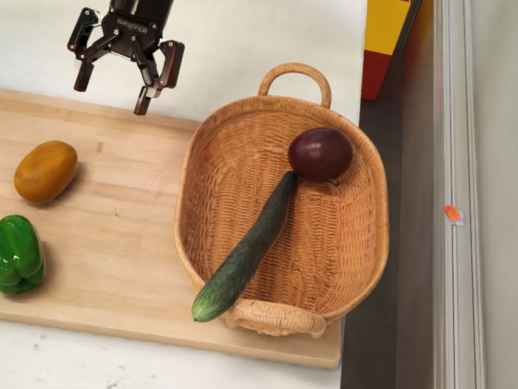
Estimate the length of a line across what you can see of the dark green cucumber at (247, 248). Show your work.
Physical size ~ 3.7 cm
Opposite edges: (238, 242), (263, 260)
Size in pixels = sqrt((263 - 238)**2 + (260 - 242)**2) = 31 px
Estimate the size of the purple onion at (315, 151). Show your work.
Physical size ~ 8.5 cm
Opposite edges: (292, 140), (348, 168)
Size in pixels = sqrt((348 - 292)**2 + (168 - 140)**2) = 63 px
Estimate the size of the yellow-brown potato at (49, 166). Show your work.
Physical size ~ 9.3 cm
Opposite edges: (21, 196), (71, 145)
Size in pixels = sqrt((71 - 21)**2 + (196 - 145)**2) = 71 px
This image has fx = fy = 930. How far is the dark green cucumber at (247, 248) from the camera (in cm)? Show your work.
Distance = focal length * physical size / size in pixels = 930 * 3.7 / 31 = 111.0 cm
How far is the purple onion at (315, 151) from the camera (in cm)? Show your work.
Distance = focal length * physical size / size in pixels = 930 * 8.5 / 63 = 125.5 cm
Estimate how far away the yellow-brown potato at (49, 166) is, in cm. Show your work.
Distance = focal length * physical size / size in pixels = 930 * 9.3 / 71 = 121.8 cm
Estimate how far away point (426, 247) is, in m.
1.75
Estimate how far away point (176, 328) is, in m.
1.12
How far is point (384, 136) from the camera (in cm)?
219.8
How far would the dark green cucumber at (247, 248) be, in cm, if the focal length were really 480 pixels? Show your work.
Distance = focal length * physical size / size in pixels = 480 * 3.7 / 31 = 57.3 cm
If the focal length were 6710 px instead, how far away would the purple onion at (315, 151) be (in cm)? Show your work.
Distance = focal length * physical size / size in pixels = 6710 * 8.5 / 63 = 905.3 cm
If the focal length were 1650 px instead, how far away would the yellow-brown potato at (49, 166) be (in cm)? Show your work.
Distance = focal length * physical size / size in pixels = 1650 * 9.3 / 71 = 216.1 cm
